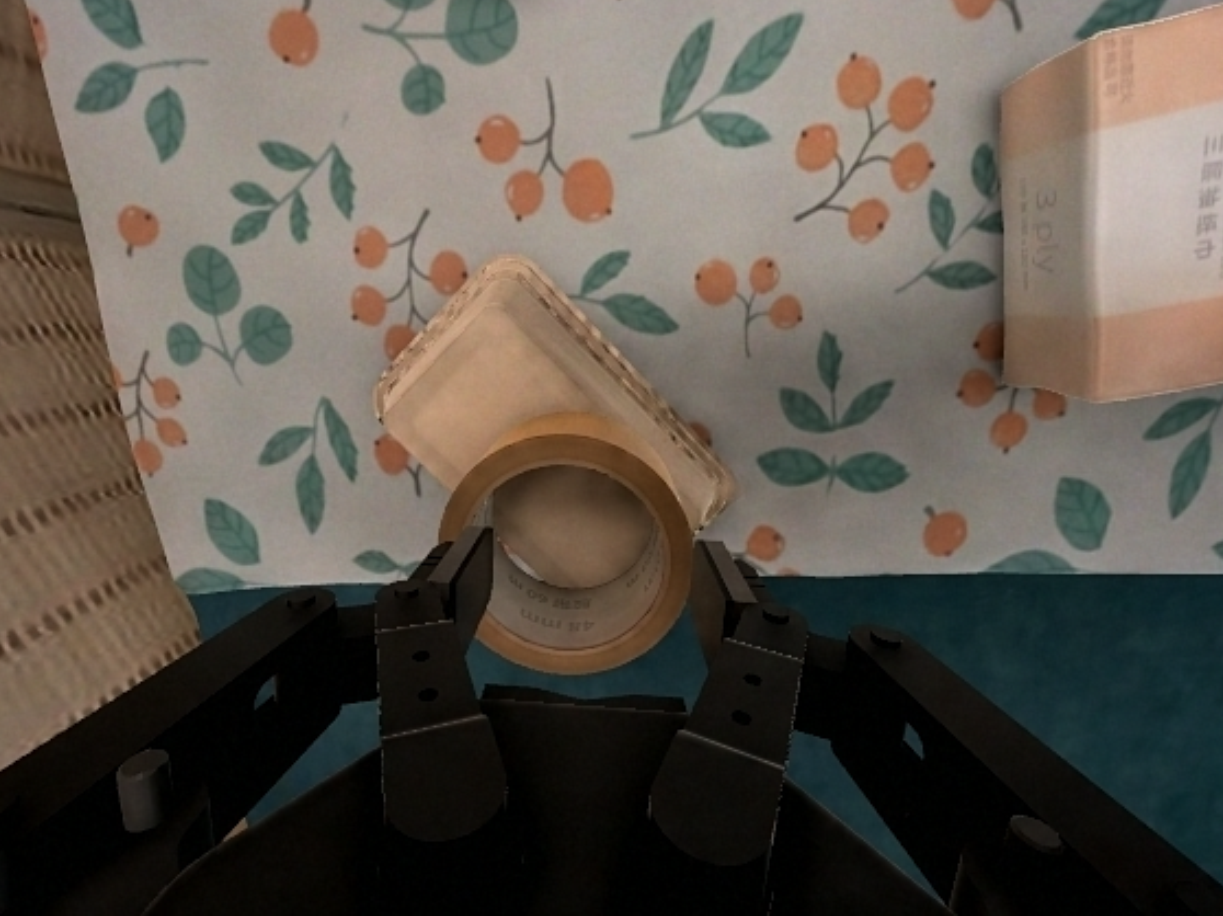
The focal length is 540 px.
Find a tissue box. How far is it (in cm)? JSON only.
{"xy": [1160, 158], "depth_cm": 20.5}
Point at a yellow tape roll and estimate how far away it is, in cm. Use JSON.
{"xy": [610, 625], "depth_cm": 22.5}
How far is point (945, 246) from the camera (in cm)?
27.0
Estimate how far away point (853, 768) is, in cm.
9.8
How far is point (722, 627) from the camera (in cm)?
11.6
